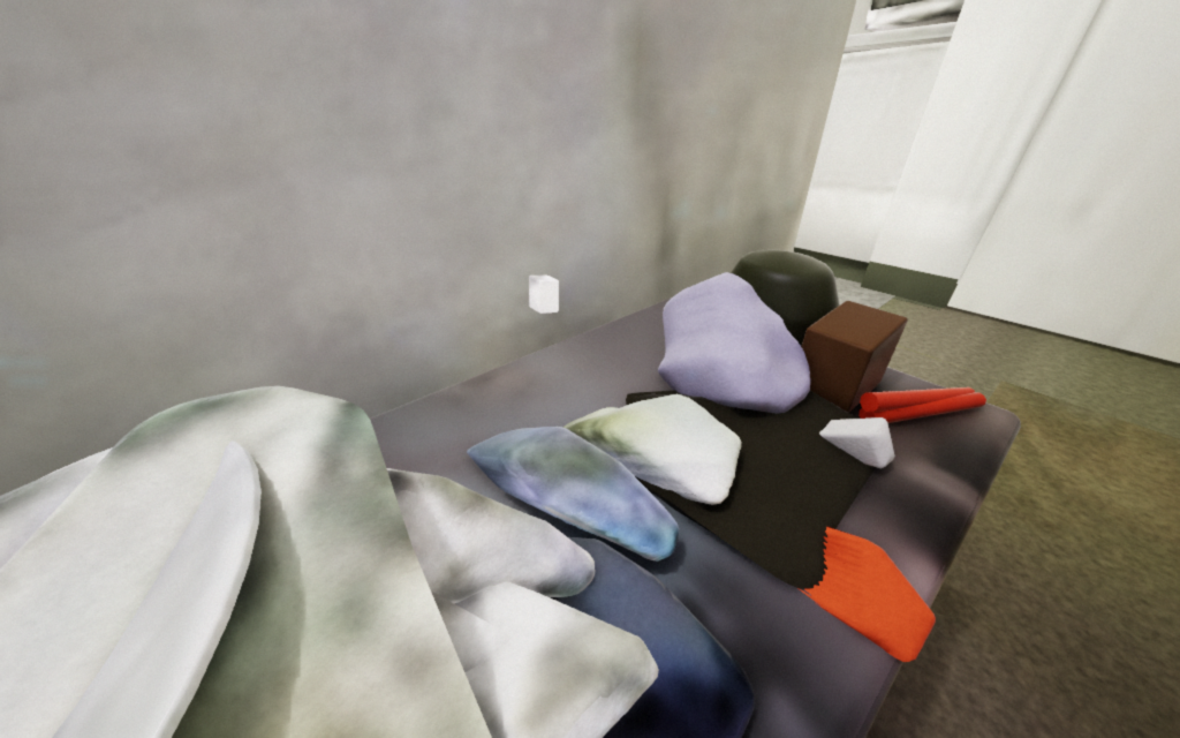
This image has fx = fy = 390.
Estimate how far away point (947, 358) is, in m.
1.25
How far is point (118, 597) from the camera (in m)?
0.10
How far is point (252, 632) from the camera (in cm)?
9.7
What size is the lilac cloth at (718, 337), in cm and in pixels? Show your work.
Physical size ~ 13.7 cm
Edge pixels: (664, 330), (802, 350)
Size in the image = sqrt((802 - 664)**2 + (350 - 330)**2) = 139 px
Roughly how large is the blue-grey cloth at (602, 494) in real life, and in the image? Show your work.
Physical size ~ 15.2 cm
Edge pixels: (490, 438), (678, 532)
Size in the image = sqrt((678 - 490)**2 + (532 - 438)**2) = 210 px
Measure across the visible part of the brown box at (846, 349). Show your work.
Physical size ~ 10.4 cm
Edge pixels: (824, 398), (866, 305)
Size in the image = sqrt((866 - 824)**2 + (398 - 305)**2) = 102 px
